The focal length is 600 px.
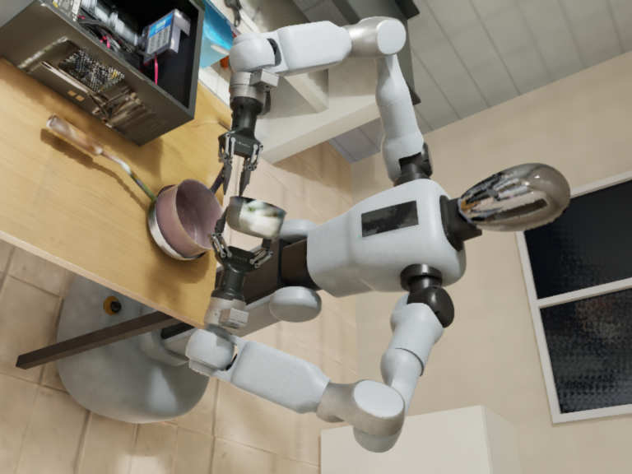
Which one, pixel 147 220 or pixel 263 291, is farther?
pixel 263 291

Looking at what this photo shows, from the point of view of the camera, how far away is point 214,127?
1809 millimetres

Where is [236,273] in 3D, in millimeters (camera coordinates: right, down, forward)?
(-163, 75, 1235)

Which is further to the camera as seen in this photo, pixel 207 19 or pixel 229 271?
pixel 207 19

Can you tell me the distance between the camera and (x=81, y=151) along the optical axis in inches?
52.97

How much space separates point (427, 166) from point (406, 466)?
1690 millimetres

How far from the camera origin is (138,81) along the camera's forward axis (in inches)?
51.63

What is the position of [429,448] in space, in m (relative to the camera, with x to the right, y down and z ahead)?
(0.514, 0.952, 2.716)

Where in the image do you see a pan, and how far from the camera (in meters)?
[70,130], 1.271 meters

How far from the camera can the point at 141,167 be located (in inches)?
58.78

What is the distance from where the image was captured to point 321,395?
113.4cm

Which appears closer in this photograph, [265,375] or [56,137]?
[265,375]

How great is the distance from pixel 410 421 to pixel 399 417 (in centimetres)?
184.4

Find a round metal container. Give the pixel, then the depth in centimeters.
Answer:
(261, 224), 119.3 centimeters

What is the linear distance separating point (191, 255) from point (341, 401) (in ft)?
1.902

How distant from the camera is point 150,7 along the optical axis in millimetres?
1585

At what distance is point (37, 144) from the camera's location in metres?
1.253

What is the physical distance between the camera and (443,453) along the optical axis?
105.13 inches

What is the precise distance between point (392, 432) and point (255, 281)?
28.47 inches
